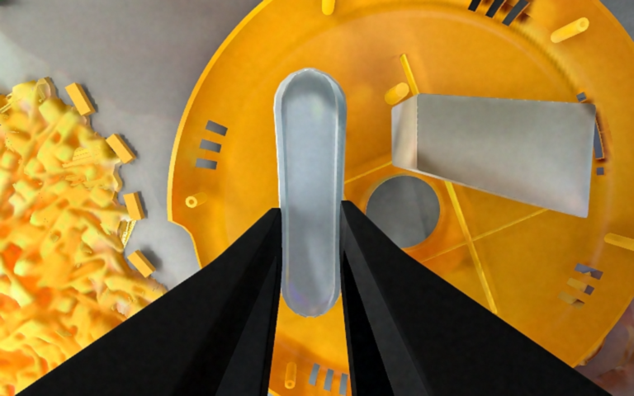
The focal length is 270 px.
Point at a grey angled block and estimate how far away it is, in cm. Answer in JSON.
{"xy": [532, 171], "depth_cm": 8.8}
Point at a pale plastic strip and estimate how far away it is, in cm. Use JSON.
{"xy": [300, 109], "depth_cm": 7.4}
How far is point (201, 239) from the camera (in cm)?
11.5
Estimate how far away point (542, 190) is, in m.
0.089
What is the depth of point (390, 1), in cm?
10.4
